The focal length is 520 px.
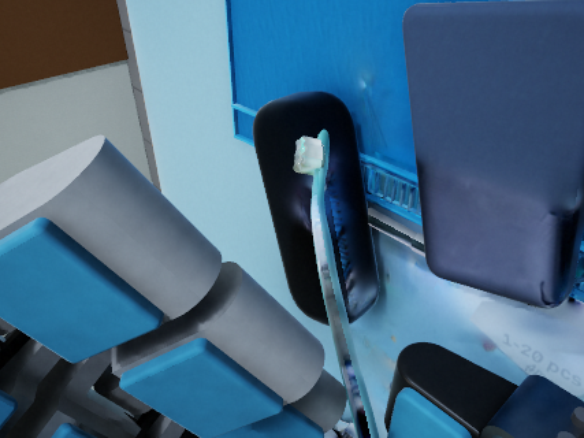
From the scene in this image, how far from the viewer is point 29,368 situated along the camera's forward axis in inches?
3.39

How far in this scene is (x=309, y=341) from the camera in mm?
92

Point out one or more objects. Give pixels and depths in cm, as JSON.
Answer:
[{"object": "green toothbrush", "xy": [315, 159], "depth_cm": 22.4}]

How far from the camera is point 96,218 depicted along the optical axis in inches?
2.55

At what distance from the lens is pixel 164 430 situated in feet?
0.337

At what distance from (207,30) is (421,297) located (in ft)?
0.781

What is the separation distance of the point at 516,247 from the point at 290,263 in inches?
5.81

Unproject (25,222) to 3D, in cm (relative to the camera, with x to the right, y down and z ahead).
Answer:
(-3.3, 0.0, 6.4)

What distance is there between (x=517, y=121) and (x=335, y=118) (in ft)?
0.336

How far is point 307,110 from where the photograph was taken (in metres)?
0.263

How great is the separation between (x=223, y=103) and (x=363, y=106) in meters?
0.150

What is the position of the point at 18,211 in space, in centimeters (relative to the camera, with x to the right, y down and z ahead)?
(-3.5, -0.1, 6.7)

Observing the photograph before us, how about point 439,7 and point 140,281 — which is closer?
point 140,281

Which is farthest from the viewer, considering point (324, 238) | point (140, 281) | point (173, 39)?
point (173, 39)

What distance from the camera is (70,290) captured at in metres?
0.069

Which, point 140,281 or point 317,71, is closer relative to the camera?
point 140,281

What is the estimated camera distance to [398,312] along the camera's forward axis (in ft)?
1.085

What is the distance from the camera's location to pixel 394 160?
276 mm
